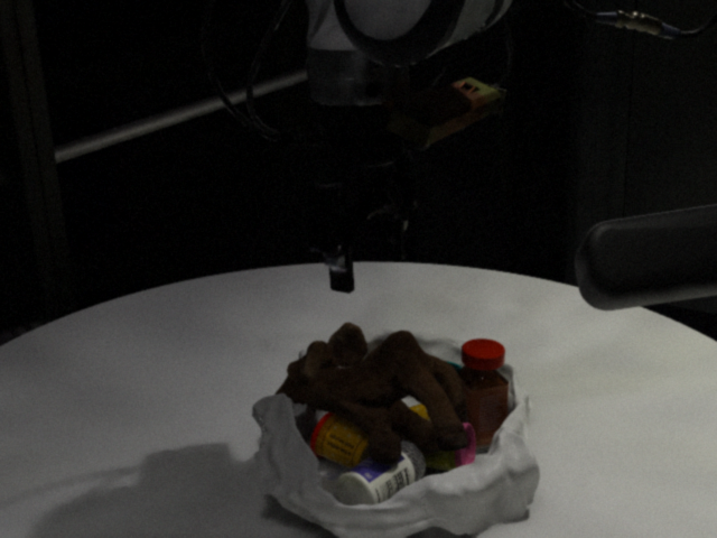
### Work out how far the spot at pixel 387,138 is from the spot at pixel 359,207.
Options: 6.7 cm | 13.1 cm | 25.6 cm | 50.3 cm
6.7 cm

### What's the range from the camera to the spot at pixel 315,501?
Options: 37.1 cm | 93.4 cm | 58.9 cm | 148.0 cm
93.4 cm

### Can you tell me which is farther away, the spot at pixel 618,289 or the brown plush animal at 404,363?
Options: the spot at pixel 618,289 | the brown plush animal at 404,363
the brown plush animal at 404,363

### For this image, determine the depth of the spot at pixel 359,207.
Options: 92.6 cm | 56.3 cm | 152.2 cm | 34.3 cm
92.6 cm

### Is the spot at pixel 266,490 at less than 200 cm from the camera?
Options: Yes | No
Yes

### What distance is the spot at pixel 387,138 from the camera at?
Options: 90.6 cm | 49.6 cm | 27.2 cm
90.6 cm

